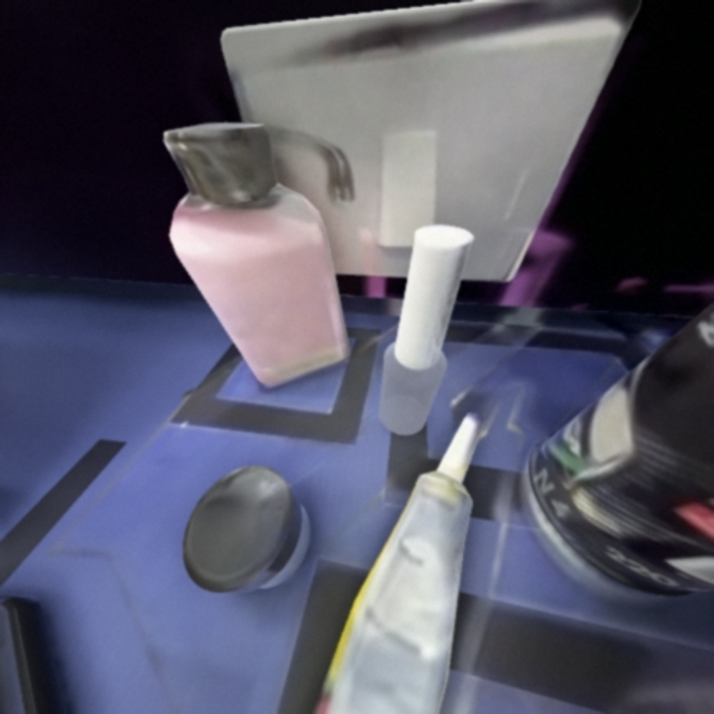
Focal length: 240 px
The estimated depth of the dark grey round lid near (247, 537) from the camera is 6.4 cm.
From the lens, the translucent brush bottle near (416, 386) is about 9.0 cm away.
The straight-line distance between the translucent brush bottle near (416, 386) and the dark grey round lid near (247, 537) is 6.8 cm.
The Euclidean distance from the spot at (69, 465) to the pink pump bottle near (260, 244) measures 14.0 cm.
